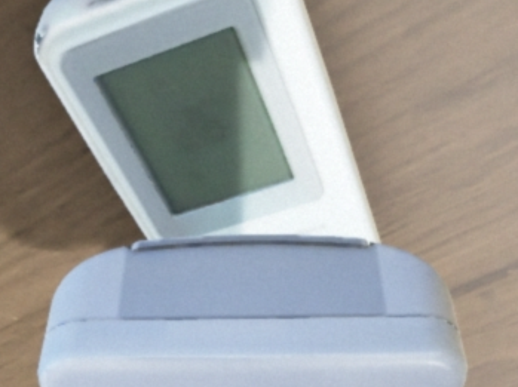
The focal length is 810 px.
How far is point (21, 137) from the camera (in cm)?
17.2
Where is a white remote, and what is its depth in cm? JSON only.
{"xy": [186, 22], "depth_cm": 12.9}
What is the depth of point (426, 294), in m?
0.085
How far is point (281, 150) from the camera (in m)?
0.149
